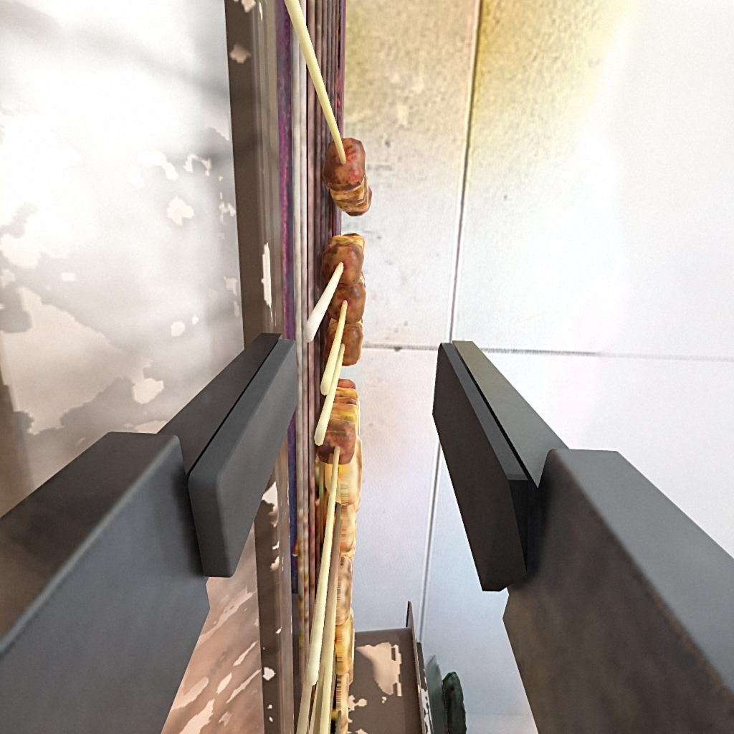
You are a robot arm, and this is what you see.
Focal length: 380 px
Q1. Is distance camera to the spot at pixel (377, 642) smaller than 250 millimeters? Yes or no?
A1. no

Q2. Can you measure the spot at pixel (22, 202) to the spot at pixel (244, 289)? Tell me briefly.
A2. It comes to 63 millimeters.

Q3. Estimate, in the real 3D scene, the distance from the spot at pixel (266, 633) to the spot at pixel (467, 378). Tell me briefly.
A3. It comes to 188 millimeters.

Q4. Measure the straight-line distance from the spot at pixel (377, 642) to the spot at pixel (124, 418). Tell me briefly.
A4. They're about 406 millimeters apart.

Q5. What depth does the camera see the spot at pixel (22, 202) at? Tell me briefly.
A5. Roughly 91 millimeters from the viewpoint.

